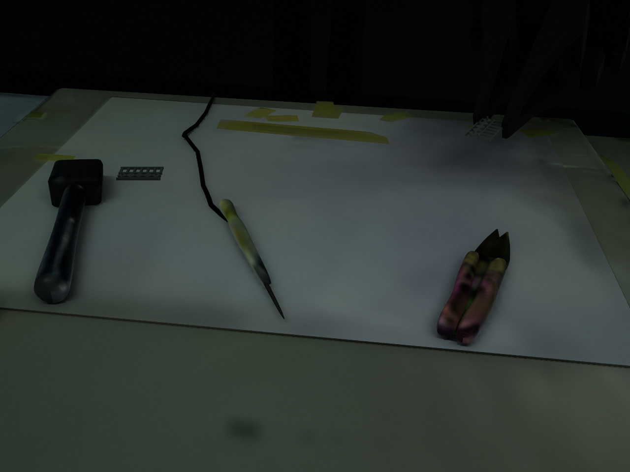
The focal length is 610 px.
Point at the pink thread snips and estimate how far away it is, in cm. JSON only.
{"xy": [453, 320], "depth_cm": 27.7}
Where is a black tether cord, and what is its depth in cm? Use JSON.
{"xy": [192, 145], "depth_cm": 43.6}
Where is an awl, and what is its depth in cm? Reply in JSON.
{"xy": [235, 222], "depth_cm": 34.4}
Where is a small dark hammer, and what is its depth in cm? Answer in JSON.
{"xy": [53, 277], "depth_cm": 28.5}
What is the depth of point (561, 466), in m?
0.228
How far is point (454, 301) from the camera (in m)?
0.289
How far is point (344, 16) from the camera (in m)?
0.974
